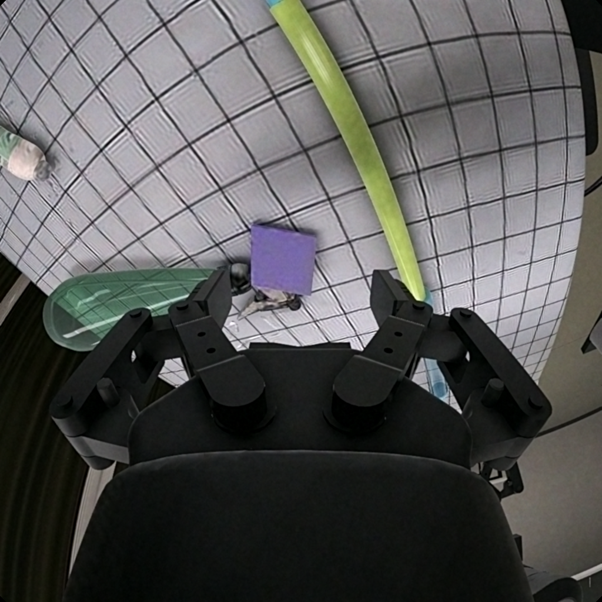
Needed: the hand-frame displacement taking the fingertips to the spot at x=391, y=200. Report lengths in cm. 7 centimeters right, 4 centimeters up, 8 centimeters forward.
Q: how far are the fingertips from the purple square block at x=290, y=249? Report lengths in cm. Around 11 centimeters.
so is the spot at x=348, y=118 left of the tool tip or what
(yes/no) No.
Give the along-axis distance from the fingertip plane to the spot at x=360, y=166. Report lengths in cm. Around 7 centimeters.
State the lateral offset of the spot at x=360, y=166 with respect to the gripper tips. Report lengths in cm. 4 centimeters right.
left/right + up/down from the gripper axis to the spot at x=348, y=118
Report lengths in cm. 3 centimeters right, 9 centimeters up.
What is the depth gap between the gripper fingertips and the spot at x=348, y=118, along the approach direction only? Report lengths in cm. Around 6 centimeters.
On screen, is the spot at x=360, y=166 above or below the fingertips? Above.
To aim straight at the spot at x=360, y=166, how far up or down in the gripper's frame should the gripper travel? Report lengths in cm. 6 centimeters up.
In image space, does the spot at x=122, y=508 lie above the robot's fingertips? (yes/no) No.
